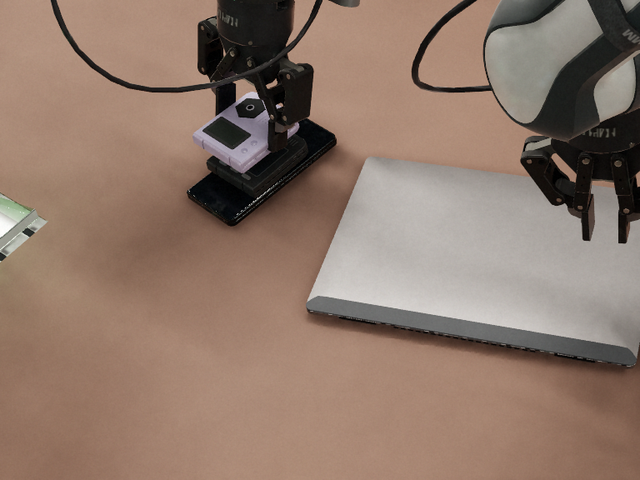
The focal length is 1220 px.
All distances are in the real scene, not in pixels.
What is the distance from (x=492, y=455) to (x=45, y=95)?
0.710 metres

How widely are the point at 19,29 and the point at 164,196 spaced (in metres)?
0.385

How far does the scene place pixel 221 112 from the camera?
1.272 m

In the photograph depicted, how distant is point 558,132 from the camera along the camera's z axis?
0.761 metres

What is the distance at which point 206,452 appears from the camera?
1058 millimetres

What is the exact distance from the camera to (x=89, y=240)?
1253 millimetres

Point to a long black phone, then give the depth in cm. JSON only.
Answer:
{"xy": [204, 192], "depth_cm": 126.3}

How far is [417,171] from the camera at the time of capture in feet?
4.080

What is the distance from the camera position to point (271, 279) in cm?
118.6

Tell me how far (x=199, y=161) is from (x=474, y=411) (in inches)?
17.27

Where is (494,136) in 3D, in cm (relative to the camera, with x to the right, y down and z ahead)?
(18.4, -11.0, 128.7)

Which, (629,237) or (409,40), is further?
(409,40)

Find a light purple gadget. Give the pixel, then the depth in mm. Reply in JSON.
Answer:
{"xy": [237, 129], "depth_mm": 1250}

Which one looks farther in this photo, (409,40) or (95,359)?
(409,40)

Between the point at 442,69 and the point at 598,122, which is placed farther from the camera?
the point at 442,69

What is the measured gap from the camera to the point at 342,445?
3.432ft

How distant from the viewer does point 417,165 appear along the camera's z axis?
1.251 metres

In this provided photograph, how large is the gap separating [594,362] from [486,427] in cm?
11.3

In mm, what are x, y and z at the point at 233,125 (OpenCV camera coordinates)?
(-89, -118, 1255)
